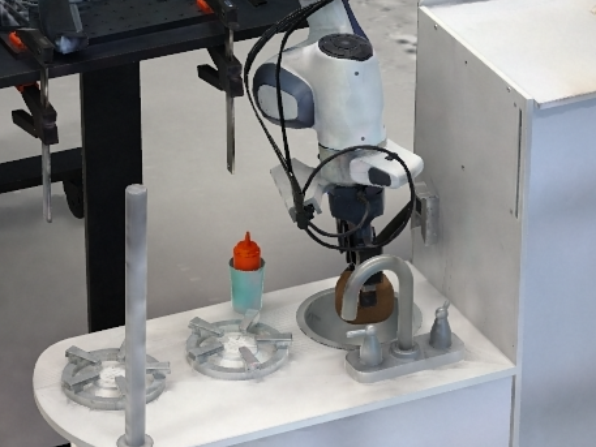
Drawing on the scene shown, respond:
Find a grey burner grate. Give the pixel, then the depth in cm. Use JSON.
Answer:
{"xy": [240, 357], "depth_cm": 421.2}

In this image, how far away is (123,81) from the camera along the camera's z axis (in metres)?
4.426

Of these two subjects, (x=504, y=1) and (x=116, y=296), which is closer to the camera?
(x=504, y=1)

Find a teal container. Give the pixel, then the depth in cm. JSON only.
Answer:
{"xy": [251, 293], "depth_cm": 432.3}

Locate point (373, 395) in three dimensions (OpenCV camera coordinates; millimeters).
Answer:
(95, 216, 4169)

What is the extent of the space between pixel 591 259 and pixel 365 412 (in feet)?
1.149

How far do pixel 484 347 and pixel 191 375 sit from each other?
383 millimetres

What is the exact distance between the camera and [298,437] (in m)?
4.138

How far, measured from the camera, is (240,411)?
4134mm

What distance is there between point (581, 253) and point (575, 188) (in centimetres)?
9.8

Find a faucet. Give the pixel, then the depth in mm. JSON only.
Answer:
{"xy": [406, 278], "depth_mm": 4168}

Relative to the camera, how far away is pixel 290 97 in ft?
13.705

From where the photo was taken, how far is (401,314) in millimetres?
4198

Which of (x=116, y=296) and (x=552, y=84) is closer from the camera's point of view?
(x=552, y=84)

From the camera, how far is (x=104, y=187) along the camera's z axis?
4487 mm

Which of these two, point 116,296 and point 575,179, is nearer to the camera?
point 575,179

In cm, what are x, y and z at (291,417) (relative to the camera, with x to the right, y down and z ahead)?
(-0.8, 24.1, 412.2)

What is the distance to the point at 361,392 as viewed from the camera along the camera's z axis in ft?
13.695

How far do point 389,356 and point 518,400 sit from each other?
0.594ft

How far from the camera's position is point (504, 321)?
166.86 inches
